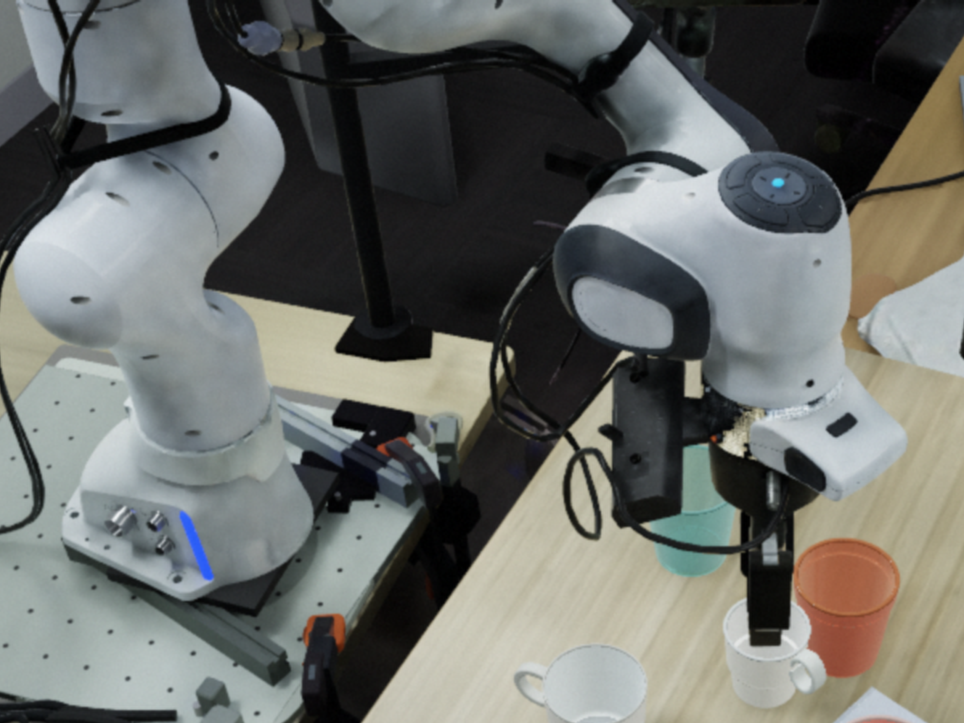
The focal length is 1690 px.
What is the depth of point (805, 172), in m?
0.957
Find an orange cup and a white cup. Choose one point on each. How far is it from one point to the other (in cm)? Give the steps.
Orange cup: at (858, 609), depth ≈ 128.1 cm
White cup: at (612, 682), depth ≈ 122.6 cm
Gap across the image ≈ 19.6 cm
Depth gap = 128.1 - 122.6 = 5.5 cm
Straight-line distance = sqrt(gap across the image^2 + depth gap^2) = sqrt(19.6^2 + 5.5^2) = 20.4 cm
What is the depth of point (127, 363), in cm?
129.0
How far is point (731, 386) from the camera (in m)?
1.013
